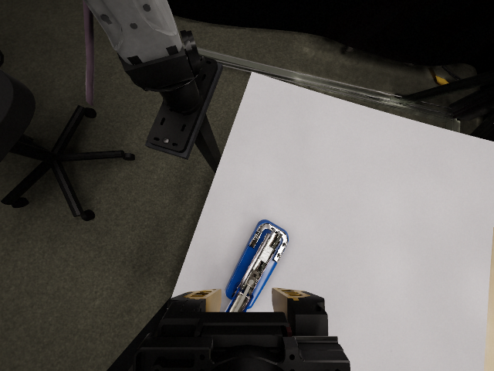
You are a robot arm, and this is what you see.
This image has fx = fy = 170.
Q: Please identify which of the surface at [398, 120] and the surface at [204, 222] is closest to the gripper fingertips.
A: The surface at [204, 222].
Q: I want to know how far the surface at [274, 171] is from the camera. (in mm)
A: 306 mm.
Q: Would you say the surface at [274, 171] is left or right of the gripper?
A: Right.
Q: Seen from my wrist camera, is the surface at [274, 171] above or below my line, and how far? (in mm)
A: 147 mm up.
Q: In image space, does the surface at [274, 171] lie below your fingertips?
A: No.
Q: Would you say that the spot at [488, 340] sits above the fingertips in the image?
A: No.
